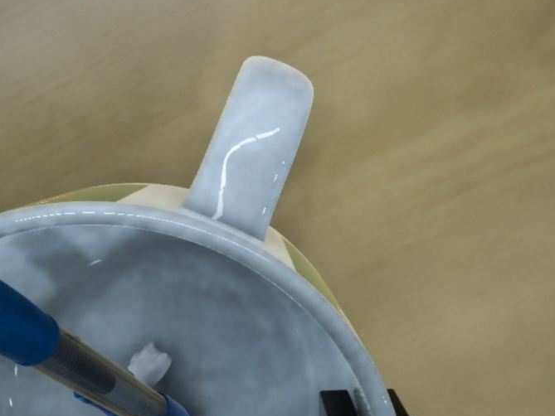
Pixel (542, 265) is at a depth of 237 millimetres.
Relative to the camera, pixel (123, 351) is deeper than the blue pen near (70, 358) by 66 millimetres.
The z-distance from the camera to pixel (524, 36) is 225 millimetres.
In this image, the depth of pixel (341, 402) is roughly 154 millimetres.
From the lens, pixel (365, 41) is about 220 millimetres away.
